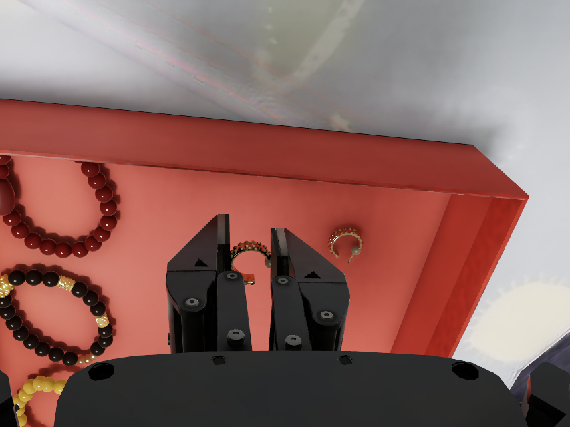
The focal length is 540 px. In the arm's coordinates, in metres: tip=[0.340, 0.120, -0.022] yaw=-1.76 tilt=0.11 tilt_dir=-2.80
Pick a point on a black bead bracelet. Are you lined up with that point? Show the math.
Black bead bracelet: at (57, 354)
Spot straight below the gripper: (237, 176)
Offset right in the picture ≈ -0.099 m
Offset up in the picture ≈ -0.102 m
Picture right, in the arm's axes = (cos(yaw), sin(yaw)) = (cos(-1.76), sin(-1.76)) = (-0.188, -0.982)
Picture up, in the arm's axes = (-sin(yaw), cos(yaw)) = (0.982, -0.188)
Move = offset right * picture right + offset up * picture up = -0.099 * (-0.188, -0.982) + (-0.102) * (0.982, -0.188) = (-0.082, 0.116) m
Goal = tip + move = (0.340, 0.120) + (-0.082, 0.116) = (0.258, 0.236) m
Distance to move = sqrt((-0.082)^2 + 0.116^2) = 0.142 m
Lined up (within 0.02 m)? 0.142 >= 0.02, so no
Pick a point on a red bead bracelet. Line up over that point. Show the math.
Red bead bracelet: at (1, 187)
Spot straight below the gripper: (237, 176)
Offset right in the picture ≈ -0.105 m
Offset up in the picture ≈ 0.004 m
Picture right, in the arm's axes = (cos(yaw), sin(yaw)) = (cos(-1.76), sin(-1.76)) = (-0.188, -0.982)
Picture up, in the arm's axes = (-sin(yaw), cos(yaw)) = (0.982, -0.188)
Move = offset right * picture right + offset up * picture up = -0.105 * (-0.188, -0.982) + 0.004 * (0.982, -0.188) = (0.024, 0.102) m
Goal = tip + move = (0.340, 0.120) + (0.024, 0.102) = (0.364, 0.222) m
Distance to move = sqrt(0.024^2 + 0.102^2) = 0.105 m
Lined up before the move (within 0.02 m)? 0.105 >= 0.02, so no
